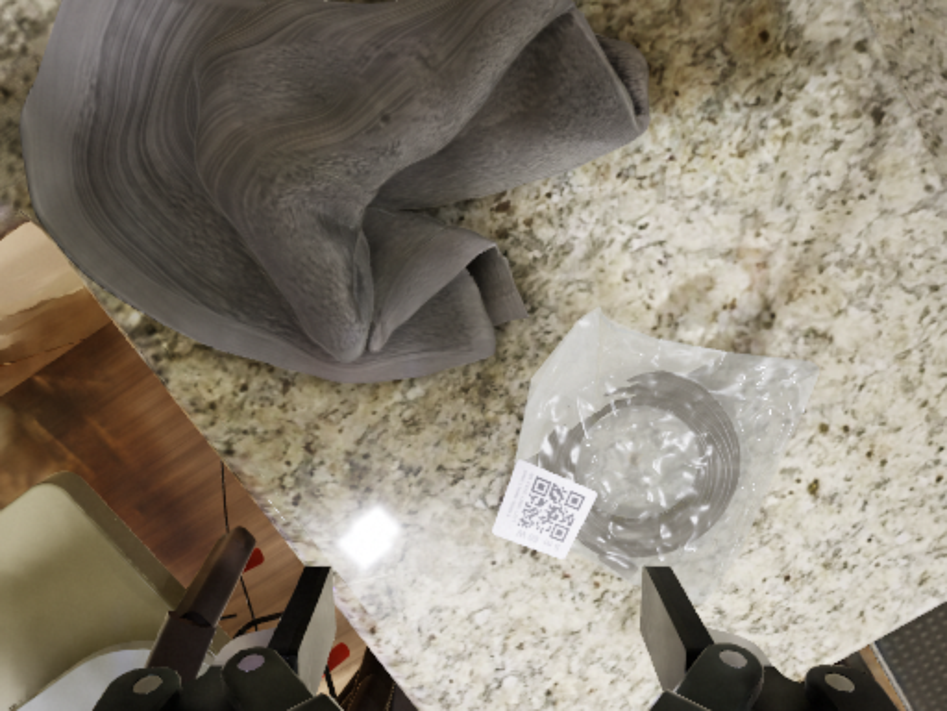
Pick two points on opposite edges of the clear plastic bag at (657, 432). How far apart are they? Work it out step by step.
True span ≈ 15.6 cm
Opposite edges: (613, 573), (685, 344)
Span in the image = √((685 − 613)² + (573 − 344)²) = 240 px
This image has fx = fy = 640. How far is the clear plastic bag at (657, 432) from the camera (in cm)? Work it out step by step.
Depth = focal length × true span / span in the image = 640 × 15.6 / 240 = 41.6 cm
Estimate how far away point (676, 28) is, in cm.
36.7
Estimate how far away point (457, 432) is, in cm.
41.3
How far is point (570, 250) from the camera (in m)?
0.391
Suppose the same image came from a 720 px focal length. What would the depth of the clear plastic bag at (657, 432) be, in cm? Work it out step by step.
Depth = focal length × true span / span in the image = 720 × 15.6 / 240 = 46.8 cm
